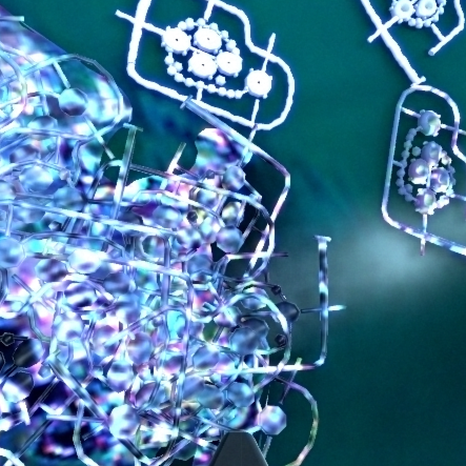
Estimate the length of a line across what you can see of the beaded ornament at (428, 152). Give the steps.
True span ≈ 3.4 cm
Edges: (421, 213), (434, 112)
Span in pixels = √((434 - 421)² + (213 - 112)²) = 102 px
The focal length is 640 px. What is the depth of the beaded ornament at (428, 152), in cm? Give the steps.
Distance from the camera = focal length · true span / span in pixels = 640 · 3.4 / 102 = 21.3 cm
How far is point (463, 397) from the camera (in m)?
0.207
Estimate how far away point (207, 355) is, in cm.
15.9
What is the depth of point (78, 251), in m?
0.154
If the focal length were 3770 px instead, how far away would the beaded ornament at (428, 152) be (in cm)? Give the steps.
Distance from the camera = focal length · true span / span in pixels = 3770 · 3.4 / 102 = 125.7 cm
